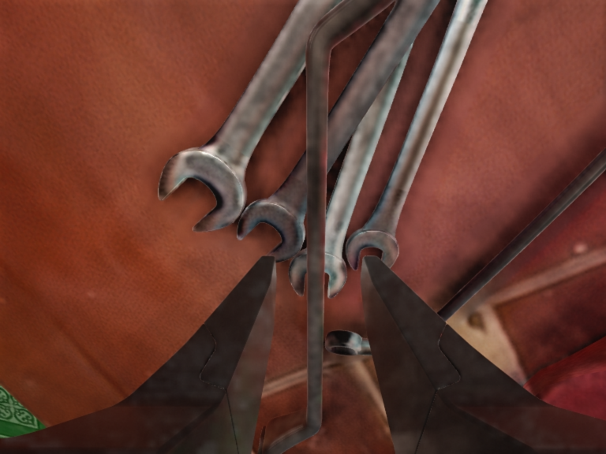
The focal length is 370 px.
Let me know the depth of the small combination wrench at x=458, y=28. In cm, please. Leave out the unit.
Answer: 10.8
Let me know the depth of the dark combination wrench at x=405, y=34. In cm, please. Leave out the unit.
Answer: 10.5
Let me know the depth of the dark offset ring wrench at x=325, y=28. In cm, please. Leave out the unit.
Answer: 9.3
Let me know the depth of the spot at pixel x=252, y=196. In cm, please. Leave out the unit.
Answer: 13.5
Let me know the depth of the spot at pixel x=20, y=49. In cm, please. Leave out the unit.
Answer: 12.1
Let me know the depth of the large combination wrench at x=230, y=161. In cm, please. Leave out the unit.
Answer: 12.5
